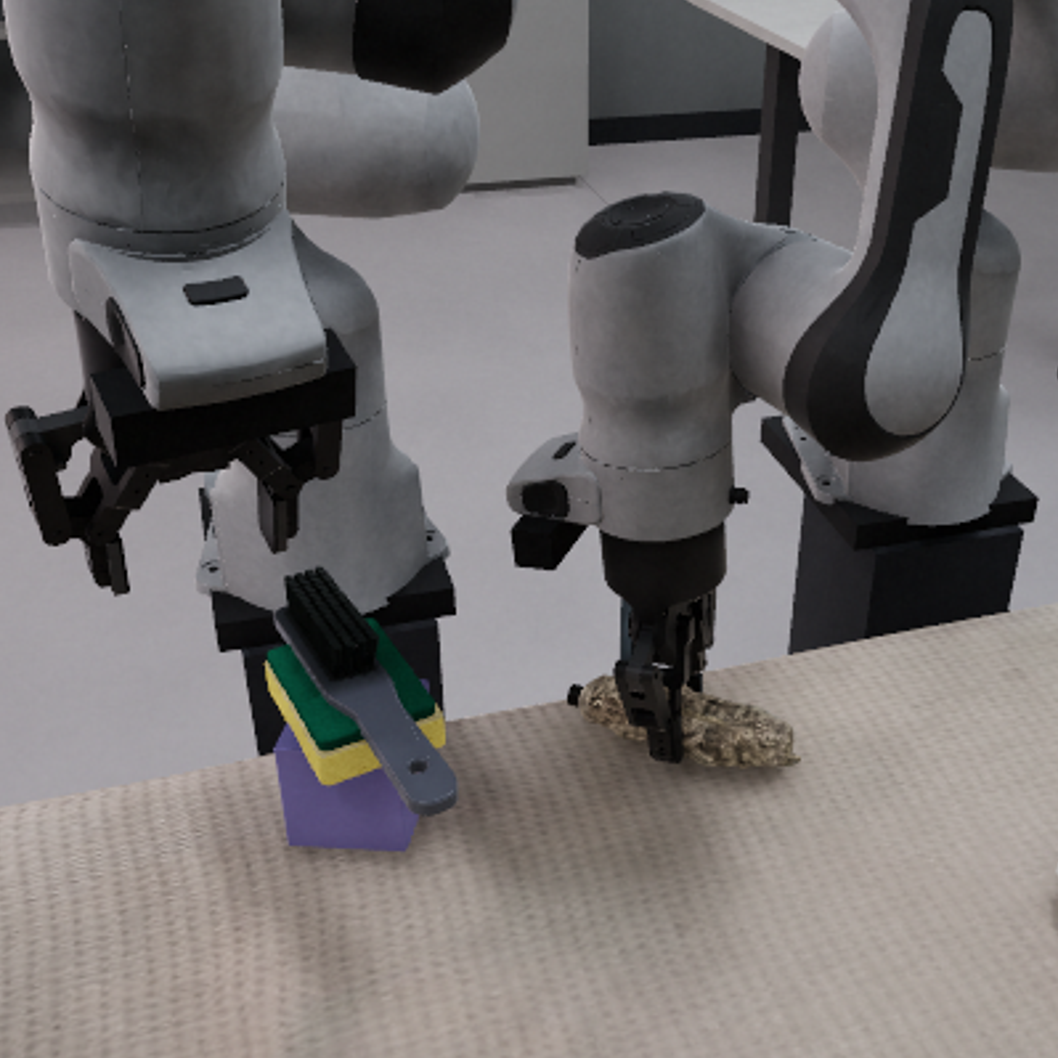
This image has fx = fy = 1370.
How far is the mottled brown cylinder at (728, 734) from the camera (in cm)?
86.9
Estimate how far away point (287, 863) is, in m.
0.80
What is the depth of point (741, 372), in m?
0.76
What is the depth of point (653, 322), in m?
0.70
